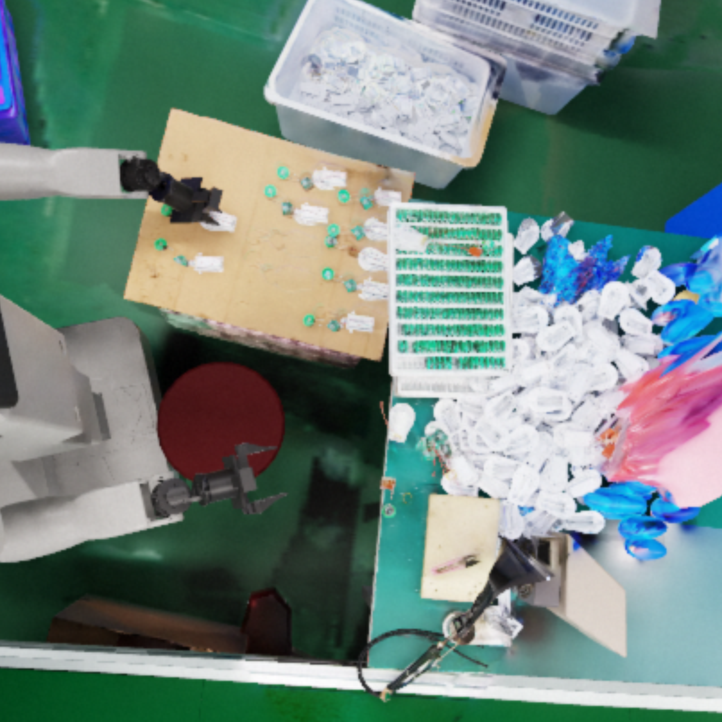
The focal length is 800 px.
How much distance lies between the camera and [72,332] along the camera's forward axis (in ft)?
6.95

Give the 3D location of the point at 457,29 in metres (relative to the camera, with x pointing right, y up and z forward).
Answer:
(0.273, 0.930, 2.282)

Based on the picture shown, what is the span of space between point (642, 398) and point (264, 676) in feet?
3.08

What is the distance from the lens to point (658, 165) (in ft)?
8.68

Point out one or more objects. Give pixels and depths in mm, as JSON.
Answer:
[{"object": "pink-red plastic bag", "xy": [665, 438], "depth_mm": 1554}, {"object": "white tray", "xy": [416, 364], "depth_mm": 1655}, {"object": "beige angular block", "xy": [592, 617], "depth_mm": 1537}, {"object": "brown board", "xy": [276, 287], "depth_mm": 1841}]

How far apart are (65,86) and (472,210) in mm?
1445

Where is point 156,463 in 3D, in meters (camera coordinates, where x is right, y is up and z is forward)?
(-0.531, -0.267, 2.097)

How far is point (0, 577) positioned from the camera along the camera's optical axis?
225.9 cm

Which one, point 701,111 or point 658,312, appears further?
point 701,111

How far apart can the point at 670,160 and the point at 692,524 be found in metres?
1.41

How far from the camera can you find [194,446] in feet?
6.28

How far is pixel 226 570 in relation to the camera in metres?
2.33

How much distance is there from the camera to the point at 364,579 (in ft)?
7.76

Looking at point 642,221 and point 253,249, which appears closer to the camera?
point 253,249

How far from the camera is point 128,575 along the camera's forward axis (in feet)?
7.53

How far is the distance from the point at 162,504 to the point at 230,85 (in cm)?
154.5

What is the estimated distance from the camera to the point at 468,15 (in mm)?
2199

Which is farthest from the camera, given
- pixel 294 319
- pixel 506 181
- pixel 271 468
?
pixel 506 181
